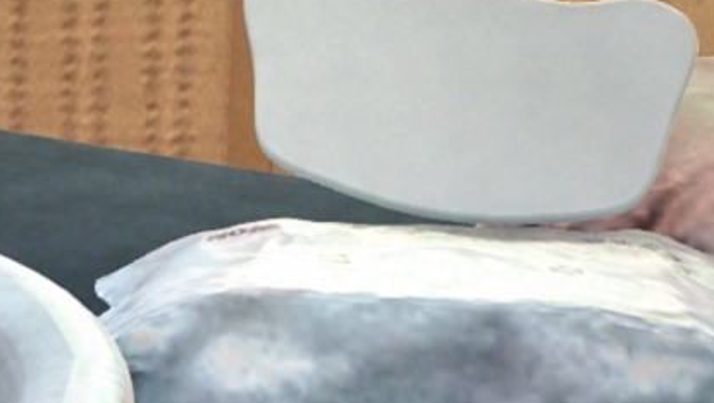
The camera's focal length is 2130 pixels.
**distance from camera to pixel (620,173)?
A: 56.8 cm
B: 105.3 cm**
A: 56.8 cm

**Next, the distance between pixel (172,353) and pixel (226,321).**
1.5 cm

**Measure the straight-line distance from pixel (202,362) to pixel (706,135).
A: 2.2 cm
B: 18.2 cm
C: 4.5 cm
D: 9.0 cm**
B: 18.2 cm

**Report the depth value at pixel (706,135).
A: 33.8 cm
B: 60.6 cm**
B: 60.6 cm

